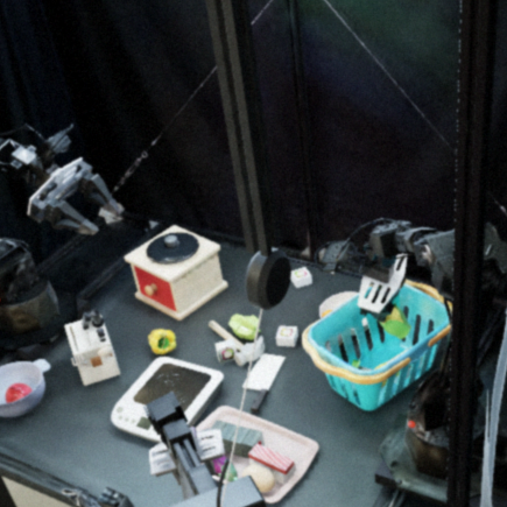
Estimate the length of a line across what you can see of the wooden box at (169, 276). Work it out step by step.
Real size ~ 22.1 cm
Edge pixels: (137, 298), (218, 244)
Apparent size = sqrt((218 - 137)**2 + (298 - 244)**2) = 97 px
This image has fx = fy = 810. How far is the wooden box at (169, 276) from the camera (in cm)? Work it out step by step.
Distance from the camera = focal length * real size / apparent size = 810 * 22.1 / 97 = 184.5 cm
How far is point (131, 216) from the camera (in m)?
2.054
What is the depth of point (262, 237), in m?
0.614
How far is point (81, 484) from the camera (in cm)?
140.0
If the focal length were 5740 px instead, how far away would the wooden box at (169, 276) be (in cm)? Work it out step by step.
Distance from the camera = focal length * real size / apparent size = 5740 * 22.1 / 97 = 1307.8 cm
